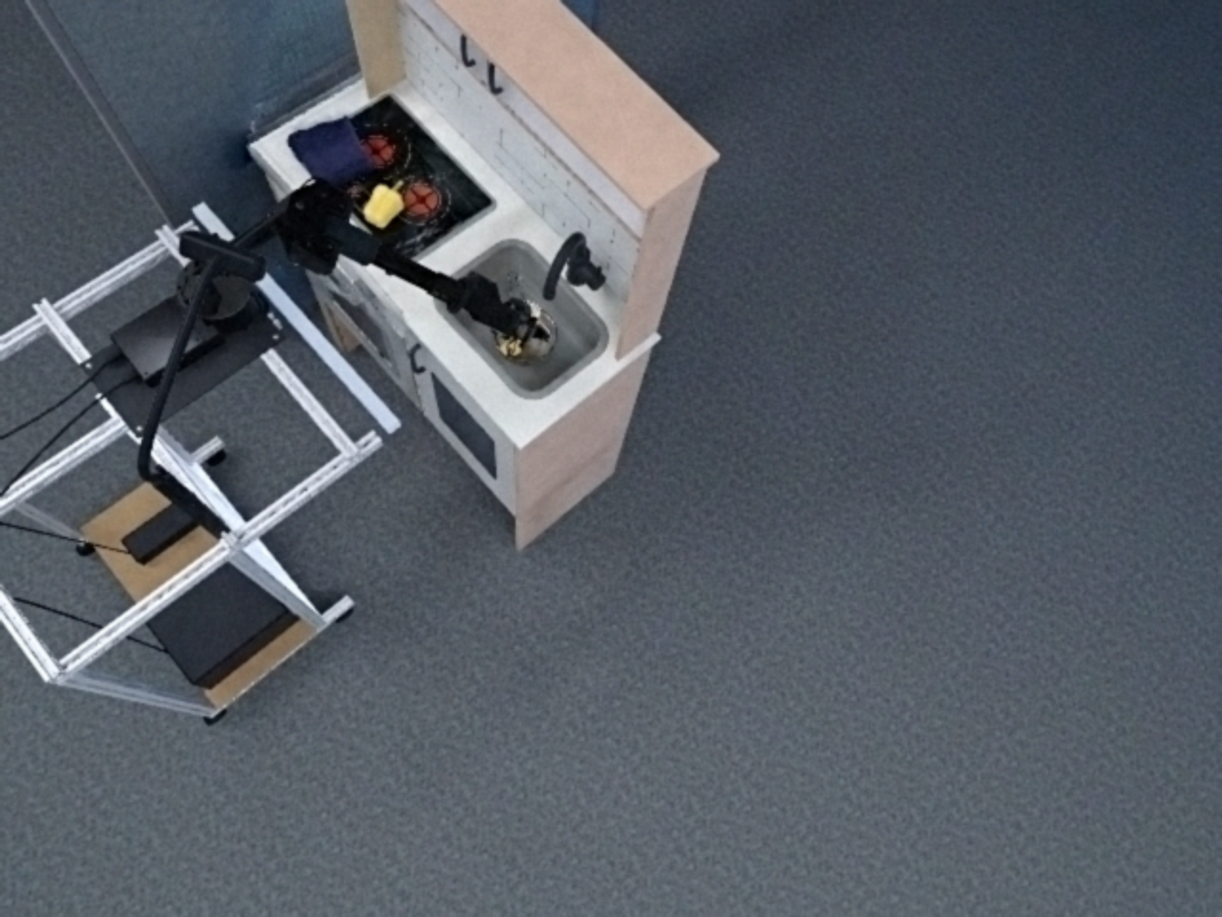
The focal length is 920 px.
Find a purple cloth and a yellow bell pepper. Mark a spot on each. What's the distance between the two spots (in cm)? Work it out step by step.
Purple cloth: pixel (338, 148), depth ≈ 143.2 cm
Yellow bell pepper: pixel (382, 201), depth ≈ 138.1 cm
Gap in the image plane ≈ 12.7 cm
Depth gap = 143.2 - 138.1 = 5.1 cm
Distance = √(gap in the image plane² + depth gap²) = √(12.7² + 5.1²) = 13.7 cm
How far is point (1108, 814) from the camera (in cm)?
189.6
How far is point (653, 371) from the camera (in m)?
2.13
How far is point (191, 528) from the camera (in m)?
1.81
